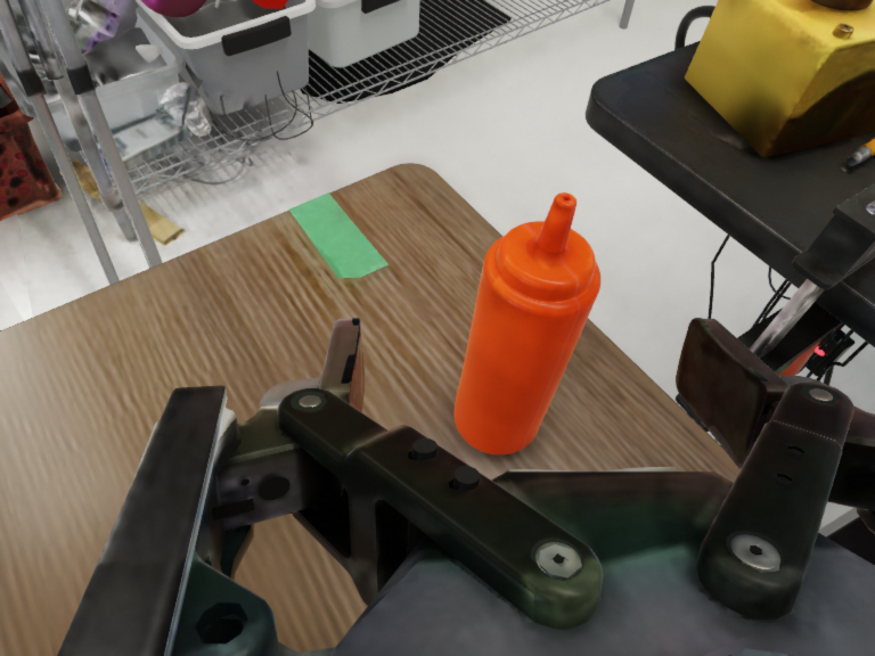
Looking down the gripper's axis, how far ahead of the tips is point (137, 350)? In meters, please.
0.080

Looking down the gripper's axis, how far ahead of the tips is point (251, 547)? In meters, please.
0.005

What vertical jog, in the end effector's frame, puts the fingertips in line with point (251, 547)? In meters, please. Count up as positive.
-0.086

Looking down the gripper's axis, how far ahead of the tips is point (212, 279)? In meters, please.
0.114

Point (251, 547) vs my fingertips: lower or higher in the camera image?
lower

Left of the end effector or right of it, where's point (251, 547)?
left

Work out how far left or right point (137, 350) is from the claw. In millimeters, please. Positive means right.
-148

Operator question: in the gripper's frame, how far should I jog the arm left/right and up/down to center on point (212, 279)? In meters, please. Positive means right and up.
[-0.123, -0.027]

